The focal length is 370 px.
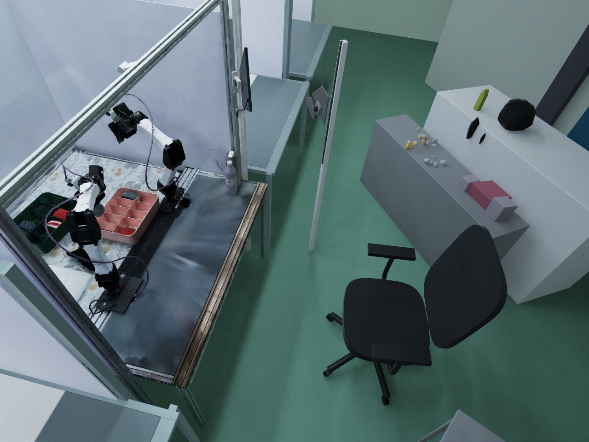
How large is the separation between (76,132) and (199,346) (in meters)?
1.020

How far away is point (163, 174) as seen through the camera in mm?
1899

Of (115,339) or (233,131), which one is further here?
(233,131)

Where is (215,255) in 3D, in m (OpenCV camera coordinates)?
(-0.405, 0.175, 1.867)

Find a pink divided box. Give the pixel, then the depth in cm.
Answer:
[123, 210], 196.7 cm

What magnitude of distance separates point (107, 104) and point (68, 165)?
1.550 meters

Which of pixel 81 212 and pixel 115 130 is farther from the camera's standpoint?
pixel 115 130

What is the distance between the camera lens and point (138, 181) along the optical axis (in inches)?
85.64

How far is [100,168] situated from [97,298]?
589 mm

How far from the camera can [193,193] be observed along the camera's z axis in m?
2.145

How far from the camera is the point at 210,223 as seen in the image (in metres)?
2.004

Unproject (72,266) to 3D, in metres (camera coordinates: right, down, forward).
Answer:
(-1.074, 0.219, 1.767)

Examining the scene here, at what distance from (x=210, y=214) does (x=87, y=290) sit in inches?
27.57

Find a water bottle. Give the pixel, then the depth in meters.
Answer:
[232,172], 2.031 meters

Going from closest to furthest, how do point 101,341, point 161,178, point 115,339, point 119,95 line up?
point 119,95 < point 101,341 < point 115,339 < point 161,178

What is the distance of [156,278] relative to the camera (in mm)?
1756

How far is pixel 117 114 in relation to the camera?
176.3cm

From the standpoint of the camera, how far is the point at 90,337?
1.096 m

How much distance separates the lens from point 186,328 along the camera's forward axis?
1.604 meters
